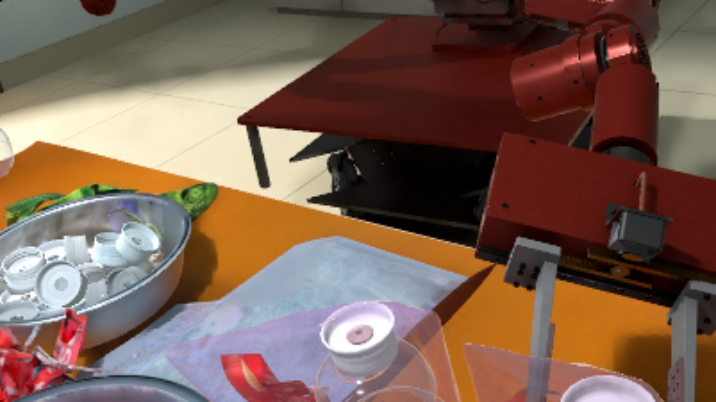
**Question:** Can you tell me which is farther away, pixel (31,388) or the green patterned cloth @ (18,208)?
A) the green patterned cloth @ (18,208)
B) pixel (31,388)
**Answer:** A) the green patterned cloth @ (18,208)

**Question:** Can you tell me which is farther away, pixel (491,251) or pixel (431,100)?
A) pixel (431,100)
B) pixel (491,251)
**Answer:** A) pixel (431,100)

**Question:** Can you tell me which is farther away, pixel (684,386) or pixel (620,147)?
A) pixel (620,147)
B) pixel (684,386)
**Answer:** A) pixel (620,147)

**Question:** Can you tell me which is farther away, pixel (277,263) or pixel (561,229)?
A) pixel (561,229)
B) pixel (277,263)
**Answer:** B) pixel (277,263)

**Question:** what's the real distance pixel (620,147) to the green patterned cloth @ (18,208)
A) 211 mm
B) 111 mm
C) 401 mm
D) 762 mm
**Answer:** D) 762 mm

**Question:** distance from pixel (491,251) to pixel (277,263)?
A) 880 mm
B) 433 mm
**Answer:** B) 433 mm

